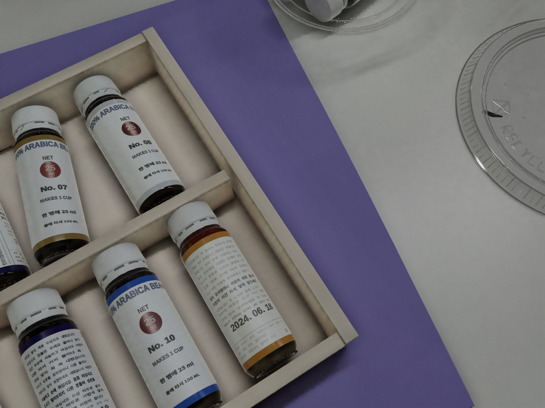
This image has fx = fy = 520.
<question>What's the range from the camera to the white-labeled bottle at (61,222)? I need it in millimetres.</question>
<answer>227</answer>
<question>Work out which of the spot at (441,2) and the spot at (291,335) is closer to the camera.</question>
<answer>spot at (291,335)</answer>
<question>Report the point-to-point distance between the white-labeled bottle at (61,222) and the spot at (275,90). I need it in millimetres.</question>
<answer>128</answer>
<question>From the camera, how far is the spot at (416,134)? I need it in millimetres.</question>
<answer>270</answer>
<question>Tell me the distance from the viewpoint to the spot at (275,90). I need it in millimetres.</question>
<answer>281</answer>
